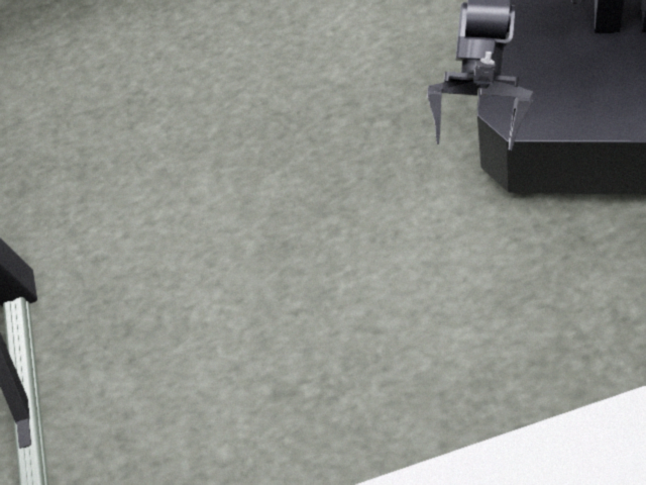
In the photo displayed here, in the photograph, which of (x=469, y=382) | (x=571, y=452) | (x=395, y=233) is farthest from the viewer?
(x=395, y=233)

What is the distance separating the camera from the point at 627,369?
6.589 ft

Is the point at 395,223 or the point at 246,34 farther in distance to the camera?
the point at 246,34

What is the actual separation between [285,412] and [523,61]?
34.59 inches

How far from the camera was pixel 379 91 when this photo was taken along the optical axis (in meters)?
2.41

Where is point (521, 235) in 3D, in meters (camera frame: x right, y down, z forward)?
(0.428, -0.014, 2.177)

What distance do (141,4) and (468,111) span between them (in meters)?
0.94

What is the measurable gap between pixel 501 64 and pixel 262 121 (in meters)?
1.09

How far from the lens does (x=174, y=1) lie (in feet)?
8.69

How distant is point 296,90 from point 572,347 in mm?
911

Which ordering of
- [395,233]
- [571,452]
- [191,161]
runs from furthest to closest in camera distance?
[191,161] → [395,233] → [571,452]

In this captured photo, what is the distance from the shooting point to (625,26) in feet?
6.82

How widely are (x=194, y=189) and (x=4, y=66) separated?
0.69m

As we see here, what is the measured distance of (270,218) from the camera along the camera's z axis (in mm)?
2306

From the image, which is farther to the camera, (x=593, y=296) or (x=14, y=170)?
(x=14, y=170)

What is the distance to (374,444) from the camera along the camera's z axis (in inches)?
79.96

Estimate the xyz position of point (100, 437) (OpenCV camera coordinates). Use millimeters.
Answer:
(-473, 413, 2142)

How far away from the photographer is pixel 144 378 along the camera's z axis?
2184 mm

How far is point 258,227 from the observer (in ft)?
7.55

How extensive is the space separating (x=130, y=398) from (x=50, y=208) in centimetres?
54.5

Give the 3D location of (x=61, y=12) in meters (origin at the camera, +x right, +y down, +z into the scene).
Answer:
(-0.702, -0.615, 2.703)

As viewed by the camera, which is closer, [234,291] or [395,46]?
[234,291]

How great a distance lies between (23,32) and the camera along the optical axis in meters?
2.69
